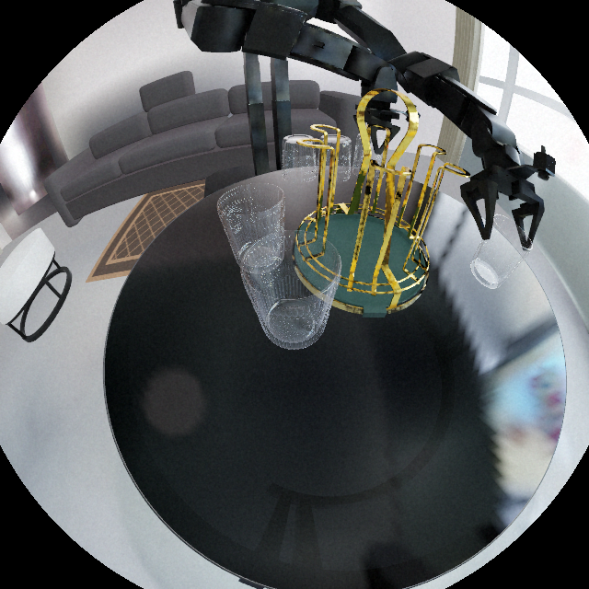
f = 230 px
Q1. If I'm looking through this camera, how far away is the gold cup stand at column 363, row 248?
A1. 319mm

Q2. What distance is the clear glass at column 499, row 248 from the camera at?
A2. 219mm

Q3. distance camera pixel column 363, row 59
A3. 242mm

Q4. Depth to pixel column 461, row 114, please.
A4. 238mm

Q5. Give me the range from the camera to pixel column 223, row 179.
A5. 934mm

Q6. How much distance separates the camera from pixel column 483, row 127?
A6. 188mm

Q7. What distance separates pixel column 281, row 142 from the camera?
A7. 708mm

